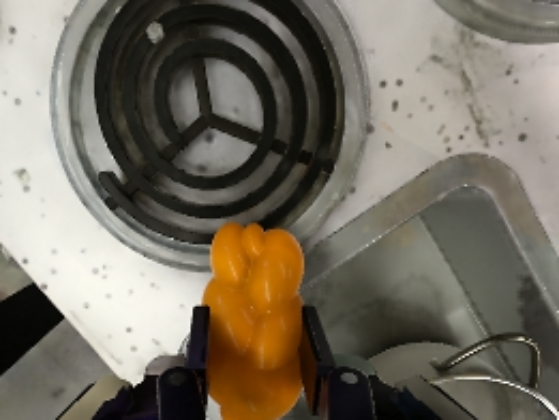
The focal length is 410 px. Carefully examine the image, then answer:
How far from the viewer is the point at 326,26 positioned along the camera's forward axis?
0.581ft

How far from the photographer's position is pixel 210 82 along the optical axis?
0.588ft

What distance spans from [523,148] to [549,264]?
0.183ft

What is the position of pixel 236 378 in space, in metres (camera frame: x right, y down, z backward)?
(-0.017, 0.061, -0.136)

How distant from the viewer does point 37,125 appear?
0.177 m

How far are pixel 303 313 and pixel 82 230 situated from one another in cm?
11.2

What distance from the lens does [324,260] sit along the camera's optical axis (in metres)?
0.196

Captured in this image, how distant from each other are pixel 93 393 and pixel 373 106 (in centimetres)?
16.0

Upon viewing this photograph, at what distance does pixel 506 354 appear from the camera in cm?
28.4

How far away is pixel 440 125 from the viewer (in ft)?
0.652

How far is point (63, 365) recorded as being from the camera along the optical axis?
2.431ft

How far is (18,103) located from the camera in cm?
17.5

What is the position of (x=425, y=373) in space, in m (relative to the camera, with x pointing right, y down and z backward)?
(0.078, 0.095, -0.228)

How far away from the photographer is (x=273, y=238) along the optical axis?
5.93 inches

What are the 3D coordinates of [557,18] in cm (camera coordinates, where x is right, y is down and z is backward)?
(10.3, -6.9, -18.9)
